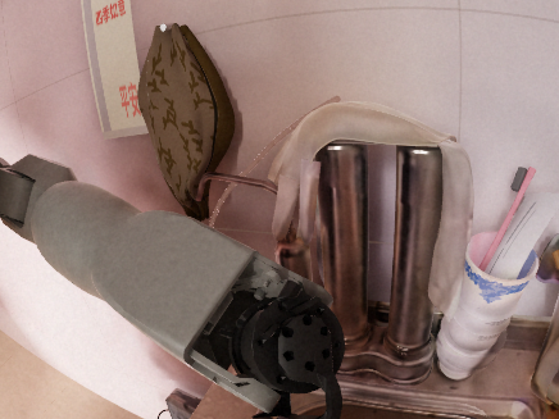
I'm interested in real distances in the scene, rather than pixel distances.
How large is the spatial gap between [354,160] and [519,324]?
1.191 feet

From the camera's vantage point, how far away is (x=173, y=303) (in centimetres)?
21.4

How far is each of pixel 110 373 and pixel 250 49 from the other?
1193mm

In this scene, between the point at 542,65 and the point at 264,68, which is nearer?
the point at 542,65

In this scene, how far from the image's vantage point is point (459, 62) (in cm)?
32.5

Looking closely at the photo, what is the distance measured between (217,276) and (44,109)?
26.14 inches

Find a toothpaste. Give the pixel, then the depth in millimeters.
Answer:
[528, 222], 293 millimeters

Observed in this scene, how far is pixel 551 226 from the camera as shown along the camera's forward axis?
0.35 meters

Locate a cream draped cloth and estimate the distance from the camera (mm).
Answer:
[355,127], 296 mm

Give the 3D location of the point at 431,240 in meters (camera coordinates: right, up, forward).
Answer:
(0.151, -0.029, 0.322)

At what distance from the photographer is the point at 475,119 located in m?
0.34

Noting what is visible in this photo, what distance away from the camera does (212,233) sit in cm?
24.6

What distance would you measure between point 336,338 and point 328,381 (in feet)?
0.11

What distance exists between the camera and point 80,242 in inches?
10.66

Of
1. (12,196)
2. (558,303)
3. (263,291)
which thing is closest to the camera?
(263,291)

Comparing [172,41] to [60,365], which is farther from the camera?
[60,365]

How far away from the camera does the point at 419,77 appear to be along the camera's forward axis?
13.83 inches

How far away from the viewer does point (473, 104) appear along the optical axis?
1.109 ft

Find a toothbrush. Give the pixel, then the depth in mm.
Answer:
(519,181), 313 mm

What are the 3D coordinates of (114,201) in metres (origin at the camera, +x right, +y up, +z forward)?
(-0.157, 0.010, 0.308)
